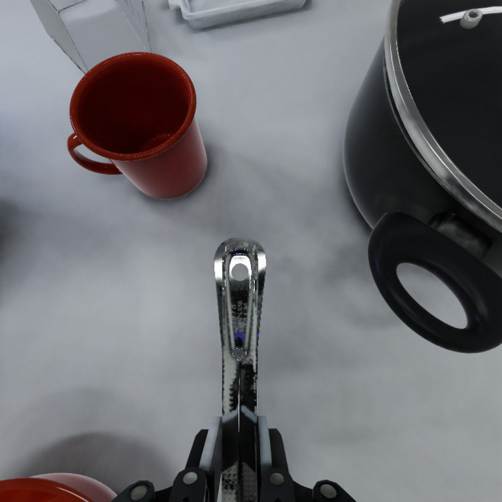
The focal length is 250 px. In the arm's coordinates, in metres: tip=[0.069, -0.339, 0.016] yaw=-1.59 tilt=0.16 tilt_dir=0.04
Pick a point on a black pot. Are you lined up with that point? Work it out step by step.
Black pot: pixel (401, 192)
Going straight down, the gripper lands at: (244, 389)
Error right in the image ≈ 0.105 m
Error up in the image ≈ 0.143 m
Image right, in the arm's axes = (cos(yaw), sin(yaw)) = (cos(-1.59), sin(-1.59)) = (-0.019, -1.000)
Image up, in the arm's axes = (-sin(yaw), cos(yaw)) = (1.000, -0.019)
Move = error right × image right + error up × image up = 0.105 × (-0.019, -1.000) + 0.143 × (1.000, -0.019) = (0.141, -0.108) m
Goal = tip + move = (0.069, -0.339) + (0.141, -0.108) = (0.210, -0.447) m
Distance to move = √(0.141² + (-0.108)²) = 0.178 m
Lined up (within 0.02 m)? 0.178 ≥ 0.02, so no
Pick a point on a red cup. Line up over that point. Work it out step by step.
Red cup: pixel (144, 121)
Going straight down, the gripper lands at: (244, 389)
Error right in the image ≈ -0.100 m
Error up in the image ≈ 0.245 m
Image right, in the arm's axes = (cos(yaw), sin(yaw)) = (cos(-1.59), sin(-1.59)) = (-0.019, -1.000)
Image up, in the arm's axes = (-sin(yaw), cos(yaw)) = (1.000, -0.019)
Move = error right × image right + error up × image up = -0.100 × (-0.019, -1.000) + 0.245 × (1.000, -0.019) = (0.247, 0.095) m
Goal = tip + move = (0.069, -0.339) + (0.247, 0.095) = (0.316, -0.244) m
Distance to move = √(0.247² + 0.095²) = 0.265 m
Lined up already (within 0.02 m)? 0.265 ≥ 0.02, so no
